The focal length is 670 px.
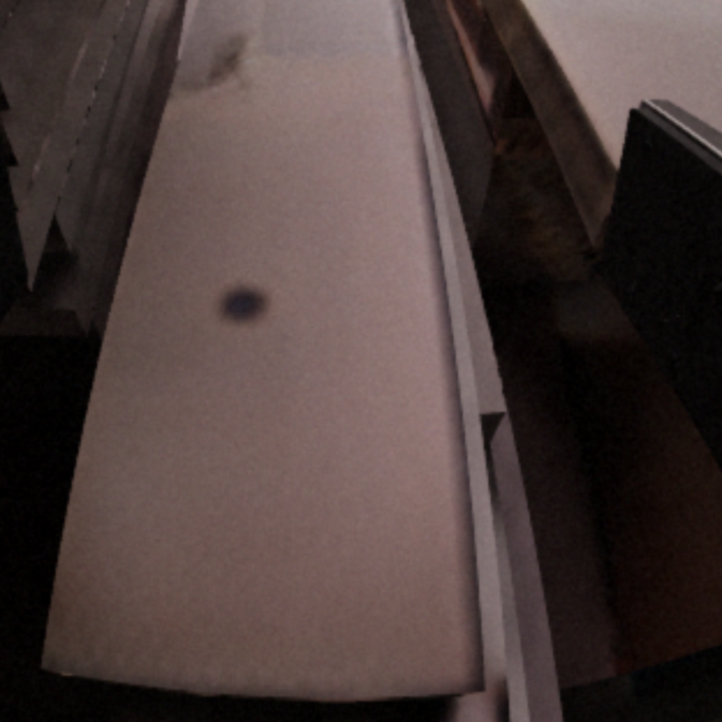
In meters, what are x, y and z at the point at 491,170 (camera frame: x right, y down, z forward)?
(0.045, -0.063, 0.216)

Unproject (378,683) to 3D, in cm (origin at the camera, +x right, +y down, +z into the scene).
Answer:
(0.3, 4.3, 8.2)

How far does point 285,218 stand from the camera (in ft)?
0.402

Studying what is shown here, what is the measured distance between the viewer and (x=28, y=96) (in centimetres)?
15.4

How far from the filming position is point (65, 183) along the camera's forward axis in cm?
19.9

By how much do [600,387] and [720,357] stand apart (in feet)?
0.665

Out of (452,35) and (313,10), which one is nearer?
(313,10)

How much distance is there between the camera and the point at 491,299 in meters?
0.272

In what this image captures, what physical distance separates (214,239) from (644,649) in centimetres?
19.0

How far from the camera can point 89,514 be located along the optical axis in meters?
0.091

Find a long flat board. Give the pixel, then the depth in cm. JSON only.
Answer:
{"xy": [290, 214], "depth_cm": 12.3}

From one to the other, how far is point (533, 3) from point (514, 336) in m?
0.146

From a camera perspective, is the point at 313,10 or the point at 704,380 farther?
the point at 313,10

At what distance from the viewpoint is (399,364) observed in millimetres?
107

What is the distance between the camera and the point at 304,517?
0.093 metres

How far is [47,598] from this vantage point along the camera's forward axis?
199 mm

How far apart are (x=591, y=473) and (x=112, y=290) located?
0.201 m
